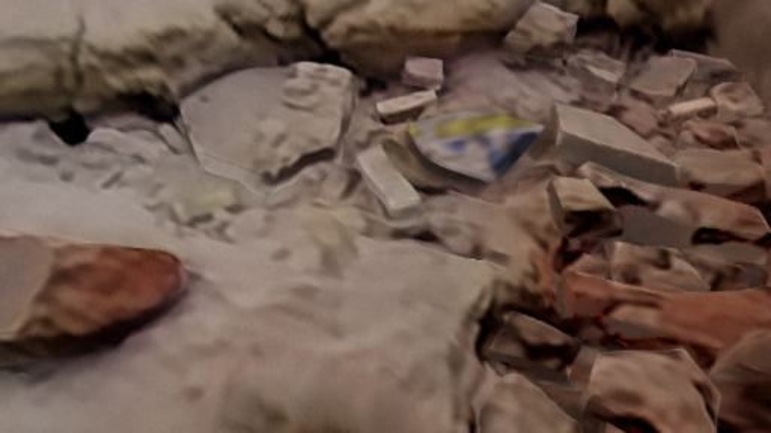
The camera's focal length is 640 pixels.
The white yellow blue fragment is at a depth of 0.27 m.
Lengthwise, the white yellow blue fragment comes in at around 0.05 m.
